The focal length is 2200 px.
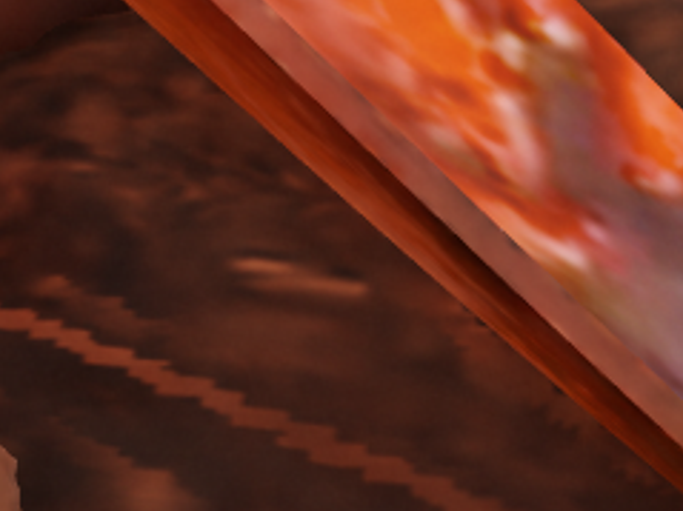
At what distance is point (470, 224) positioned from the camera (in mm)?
132

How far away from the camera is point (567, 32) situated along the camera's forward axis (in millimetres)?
195

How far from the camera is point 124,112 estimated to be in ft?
0.699

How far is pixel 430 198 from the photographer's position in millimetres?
132

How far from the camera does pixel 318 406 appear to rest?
179 mm

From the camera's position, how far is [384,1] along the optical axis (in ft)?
0.611

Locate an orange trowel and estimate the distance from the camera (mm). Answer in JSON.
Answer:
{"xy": [412, 9], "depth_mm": 188}
